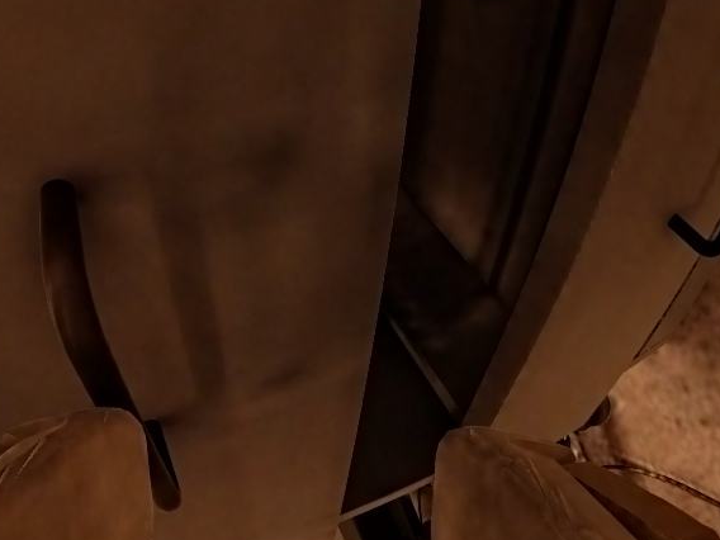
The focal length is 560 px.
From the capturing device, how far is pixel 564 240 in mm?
208

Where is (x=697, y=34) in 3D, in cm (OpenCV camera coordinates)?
(11.4, -7.2, 14.9)

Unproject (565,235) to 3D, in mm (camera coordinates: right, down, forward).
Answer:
(80, -12, 206)

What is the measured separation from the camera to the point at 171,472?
141 millimetres

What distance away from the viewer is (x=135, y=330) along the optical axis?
122 millimetres

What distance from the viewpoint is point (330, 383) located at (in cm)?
17.9

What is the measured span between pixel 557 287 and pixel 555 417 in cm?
18.5

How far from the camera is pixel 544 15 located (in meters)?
0.313

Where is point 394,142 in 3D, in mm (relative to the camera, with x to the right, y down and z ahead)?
(8, -28, 119)

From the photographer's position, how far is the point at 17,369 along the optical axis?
11.3 cm

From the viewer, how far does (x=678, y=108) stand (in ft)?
0.564

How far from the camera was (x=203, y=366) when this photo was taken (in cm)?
14.3

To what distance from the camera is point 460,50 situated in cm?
40.2

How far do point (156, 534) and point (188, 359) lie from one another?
0.126 m

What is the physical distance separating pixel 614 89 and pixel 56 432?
0.176 metres

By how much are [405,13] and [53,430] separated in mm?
90

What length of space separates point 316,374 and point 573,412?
0.286 m

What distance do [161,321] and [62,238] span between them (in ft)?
0.162
